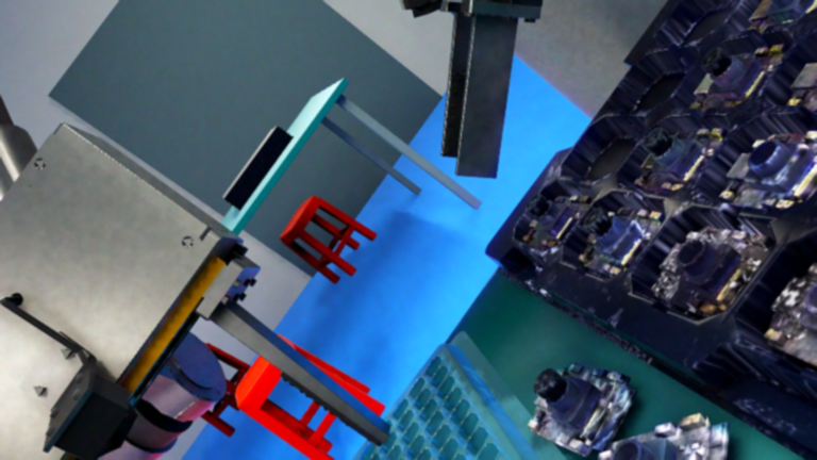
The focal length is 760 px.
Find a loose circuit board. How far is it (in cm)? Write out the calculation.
Location: (568, 413)
Edge pixels: (559, 445), (595, 367)
Span in the image = √((595 − 559)² + (445 − 367)²) = 86 px
Actual span ≈ 4.0 cm
Depth = focal length × actual span ÷ span in the image = 760 × 4.0 ÷ 86 = 35.3 cm
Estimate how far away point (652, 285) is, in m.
0.36
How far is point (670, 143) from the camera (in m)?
0.40
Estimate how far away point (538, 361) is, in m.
0.42
